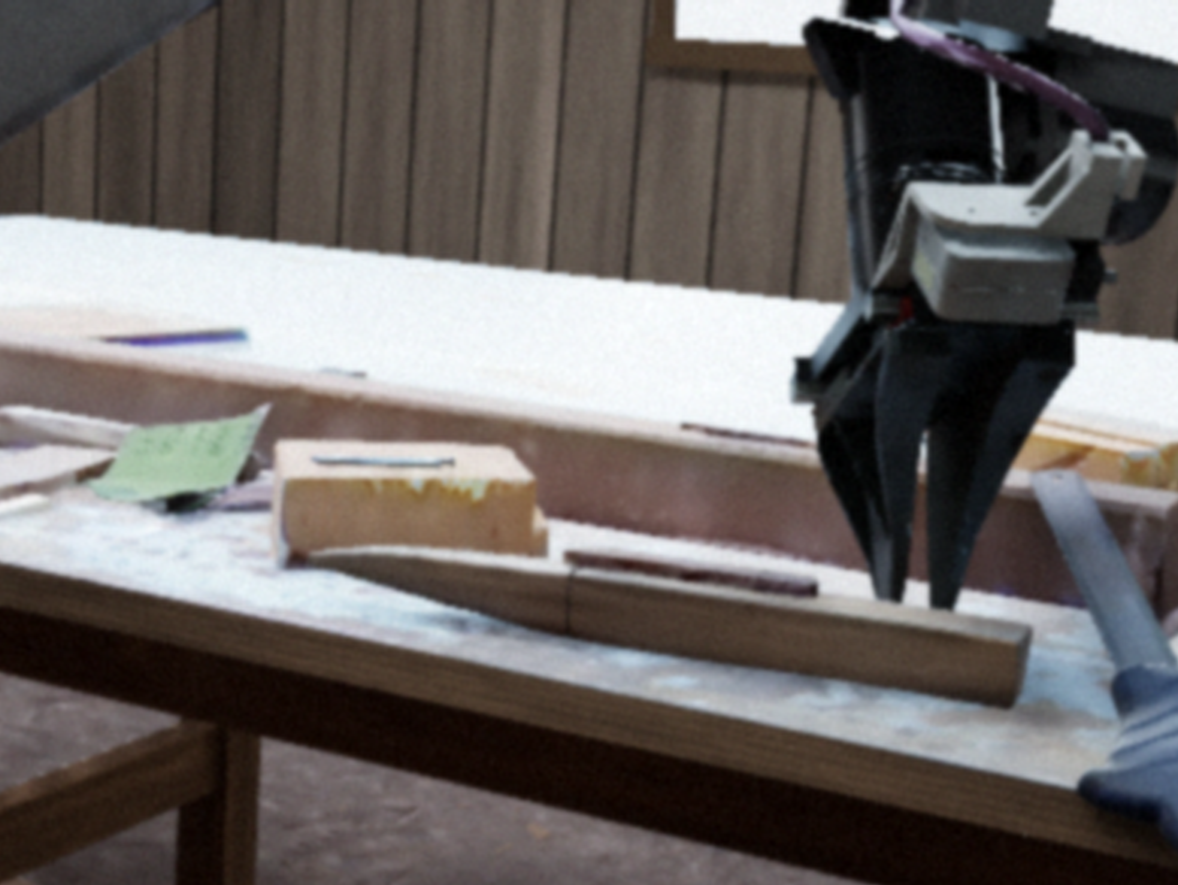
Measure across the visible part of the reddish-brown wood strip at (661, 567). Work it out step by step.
Real size ≈ 9.4 cm
Opposite edges: (563, 553), (816, 589)
Size in the image = √((816 - 563)² + (589 - 553)²) = 256 px
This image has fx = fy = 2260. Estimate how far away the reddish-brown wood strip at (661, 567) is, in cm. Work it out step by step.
Distance = focal length × real size / size in the image = 2260 × 9.4 / 256 = 83.0 cm
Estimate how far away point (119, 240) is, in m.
2.209
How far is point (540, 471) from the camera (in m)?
1.030
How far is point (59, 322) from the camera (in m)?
1.486
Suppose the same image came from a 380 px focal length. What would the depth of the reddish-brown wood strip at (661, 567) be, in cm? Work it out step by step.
Distance = focal length × real size / size in the image = 380 × 9.4 / 256 = 14.0 cm
